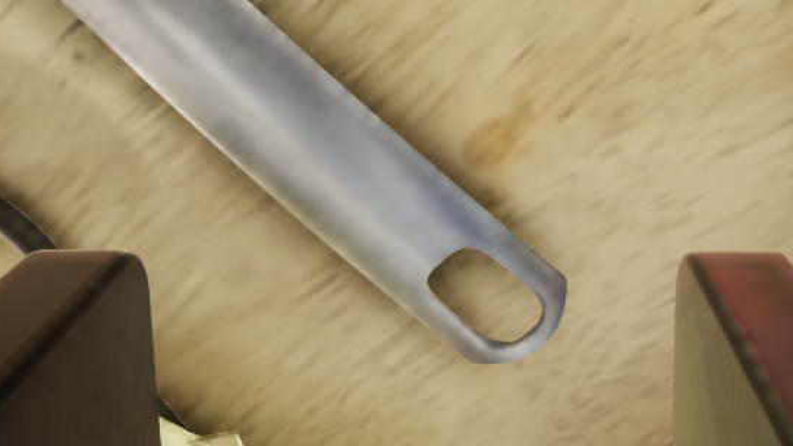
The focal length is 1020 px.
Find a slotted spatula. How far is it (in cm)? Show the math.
Pixel: (173, 35)
Edges: (189, 123), (275, 26)
Apparent size = √((275 − 189)² + (123 − 26)²) = 130 px
True size ≈ 2.0 cm
Depth = focal length × true size ÷ apparent size = 1020 × 2.0 ÷ 130 = 15.7 cm
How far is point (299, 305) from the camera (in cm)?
18.5
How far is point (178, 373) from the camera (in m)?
0.19
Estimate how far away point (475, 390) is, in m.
0.19
